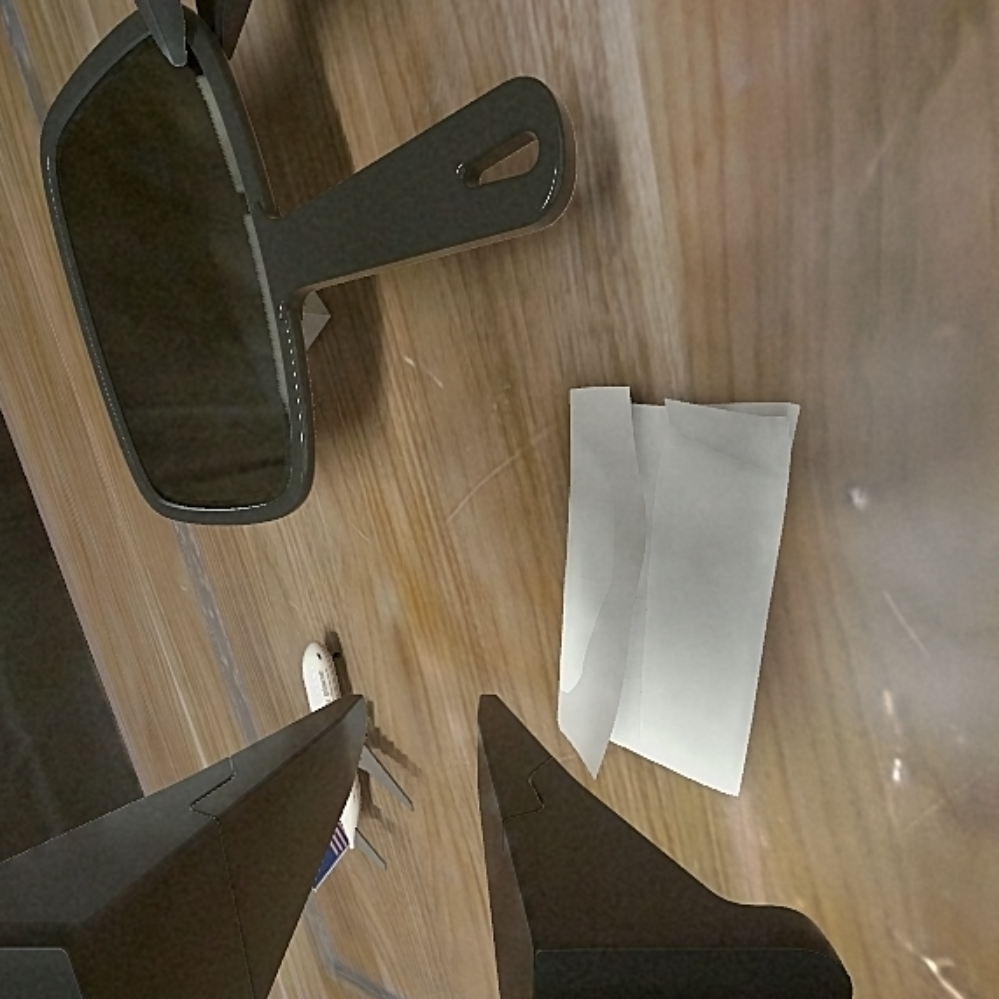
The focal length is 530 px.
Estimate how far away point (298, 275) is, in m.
0.17
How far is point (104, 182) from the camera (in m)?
0.22
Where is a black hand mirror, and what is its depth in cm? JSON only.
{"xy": [207, 298], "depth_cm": 20.6}
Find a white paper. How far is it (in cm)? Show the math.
Pixel: (663, 548)
Edge pixels: (565, 580), (769, 599)
Size in pixels = sqrt((769 - 565)^2 + (599 - 580)^2) = 205 px
Actual size: about 7.4 cm
Distance = focal length * actual size / size in pixels = 530 * 7.4 / 205 = 19.1 cm
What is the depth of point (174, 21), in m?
0.16
